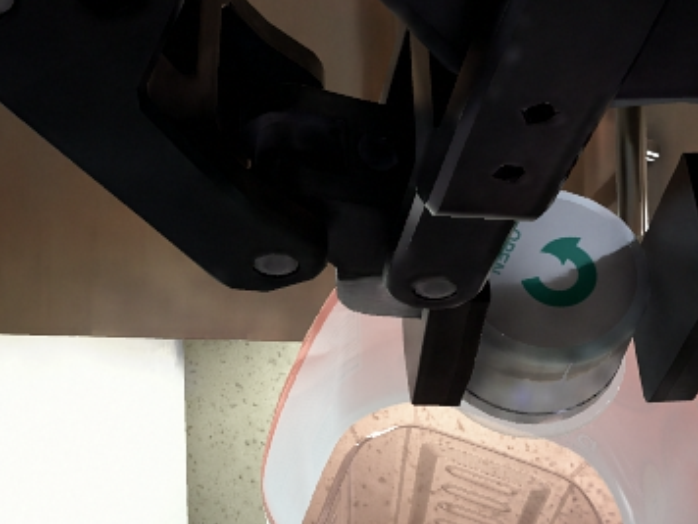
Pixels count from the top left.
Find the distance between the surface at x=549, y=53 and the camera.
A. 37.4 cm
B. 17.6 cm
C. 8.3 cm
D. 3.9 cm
C. 8.3 cm
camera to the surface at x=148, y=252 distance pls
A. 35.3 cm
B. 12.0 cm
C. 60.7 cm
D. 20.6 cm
C. 60.7 cm
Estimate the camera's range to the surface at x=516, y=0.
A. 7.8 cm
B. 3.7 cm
A. 7.8 cm
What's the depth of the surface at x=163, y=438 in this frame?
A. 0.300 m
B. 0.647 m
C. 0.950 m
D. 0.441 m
C. 0.950 m
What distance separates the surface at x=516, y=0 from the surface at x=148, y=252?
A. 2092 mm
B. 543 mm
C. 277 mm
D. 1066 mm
B. 543 mm
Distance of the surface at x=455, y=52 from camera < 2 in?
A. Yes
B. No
B. No
